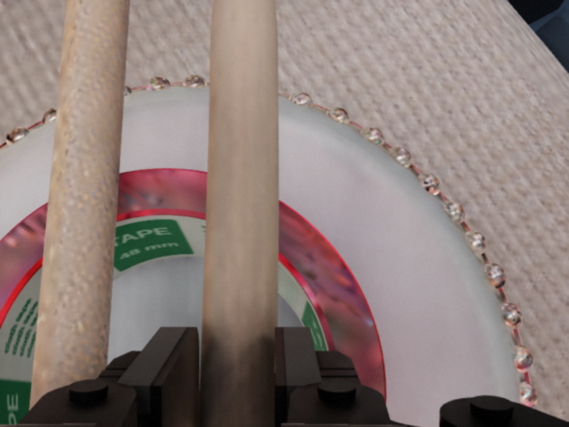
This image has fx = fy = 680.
Input: Give me the range from the camera to the wooden drumstick at (x=80, y=236).
Output: roughly 0.149 m
Input: What distance is the surface at (x=176, y=364) from the camera at?
Output: roughly 0.106 m
Input: Estimate the camera's range to the surface at (x=230, y=132).
Output: roughly 0.140 m
Input: How far is the surface at (x=325, y=323) from where the picture was taken?
Output: roughly 0.159 m
Input: I'd like the distance from the camera to the surface at (x=471, y=417).
Output: roughly 0.080 m
Input: From where this photo was taken, how far away is the surface at (x=123, y=335)?
Output: roughly 0.207 m
Input: How far back from the lens is the surface at (x=258, y=185)?
Output: roughly 0.138 m
